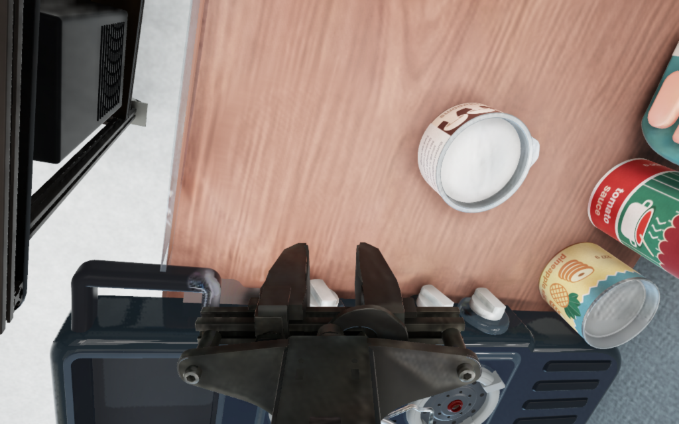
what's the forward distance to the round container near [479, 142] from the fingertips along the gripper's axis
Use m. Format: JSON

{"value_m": 0.087}

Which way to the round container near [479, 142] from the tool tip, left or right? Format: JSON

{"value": "right"}

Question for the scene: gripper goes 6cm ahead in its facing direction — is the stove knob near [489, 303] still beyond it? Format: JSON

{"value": true}

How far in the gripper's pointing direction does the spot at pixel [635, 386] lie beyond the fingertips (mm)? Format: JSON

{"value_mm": 119}

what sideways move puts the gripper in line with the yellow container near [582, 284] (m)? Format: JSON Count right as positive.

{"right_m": 0.191}

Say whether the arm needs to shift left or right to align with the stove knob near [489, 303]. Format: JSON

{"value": "right"}

